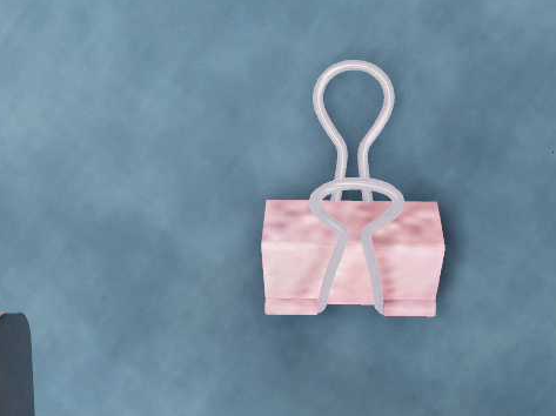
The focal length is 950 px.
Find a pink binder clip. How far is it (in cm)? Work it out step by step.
Position in the image: (360, 259)
Opposite edges: (353, 60), (353, 304)
Apparent size = 304 - 60 = 244 px
Actual size: about 4.5 cm
Distance = focal length * actual size / apparent size = 950 * 4.5 / 244 = 17.5 cm
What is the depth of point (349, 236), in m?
0.164
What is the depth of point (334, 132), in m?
0.171
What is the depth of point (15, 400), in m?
0.108
